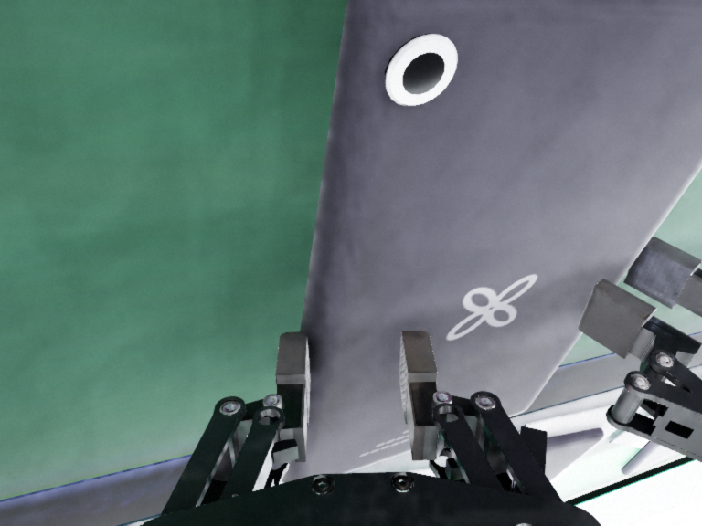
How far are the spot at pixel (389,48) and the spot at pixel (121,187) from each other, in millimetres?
about 102mm
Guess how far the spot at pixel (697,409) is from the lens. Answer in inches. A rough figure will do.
about 6in
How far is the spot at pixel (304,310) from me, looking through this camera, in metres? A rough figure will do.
about 0.17m
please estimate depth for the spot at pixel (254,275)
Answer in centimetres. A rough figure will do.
about 23cm
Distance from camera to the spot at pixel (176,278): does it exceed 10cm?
yes
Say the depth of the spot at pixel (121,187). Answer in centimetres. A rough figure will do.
about 18cm
